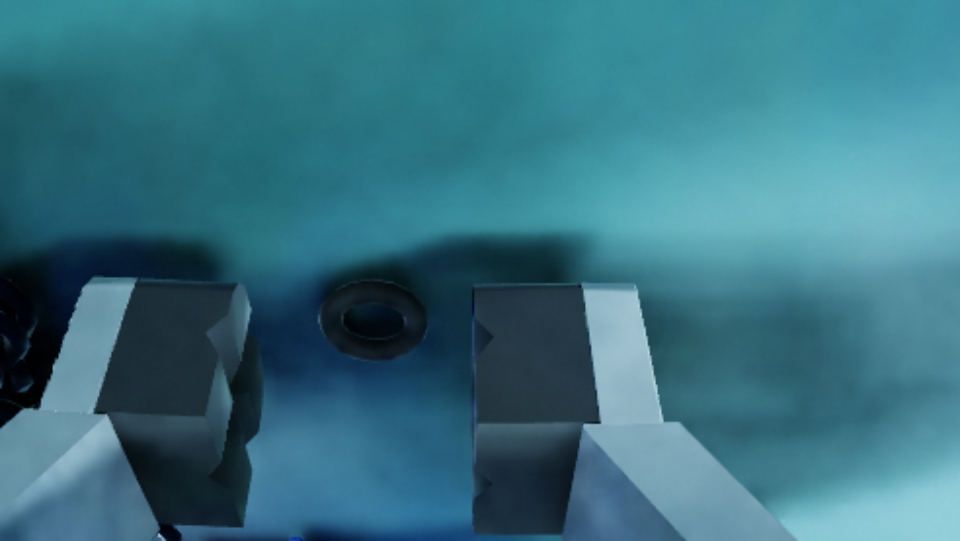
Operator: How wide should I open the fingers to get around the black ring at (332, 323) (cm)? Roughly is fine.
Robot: 1cm
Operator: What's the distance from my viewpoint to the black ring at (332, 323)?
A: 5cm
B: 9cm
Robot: B: 9cm
